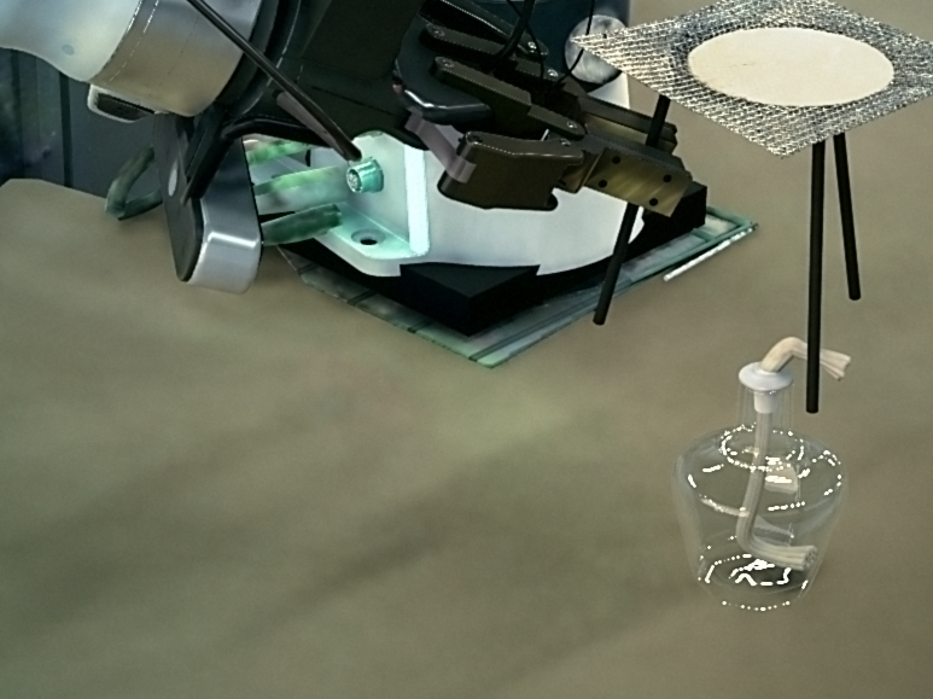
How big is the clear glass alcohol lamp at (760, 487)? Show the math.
True size ≈ 9.4 cm
Edge pixels: (737, 395), (789, 603)
Size in the image = √((789 - 737)² + (603 - 395)²) = 214 px
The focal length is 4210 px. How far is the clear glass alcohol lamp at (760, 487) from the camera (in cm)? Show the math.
Depth = focal length × true size / size in the image = 4210 × 9.4 / 214 = 184.9 cm
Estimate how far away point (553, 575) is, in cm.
180.8
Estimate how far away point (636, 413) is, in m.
1.936
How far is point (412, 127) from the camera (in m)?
1.657
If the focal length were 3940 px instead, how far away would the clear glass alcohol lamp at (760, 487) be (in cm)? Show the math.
Depth = focal length × true size / size in the image = 3940 × 9.4 / 214 = 173.1 cm
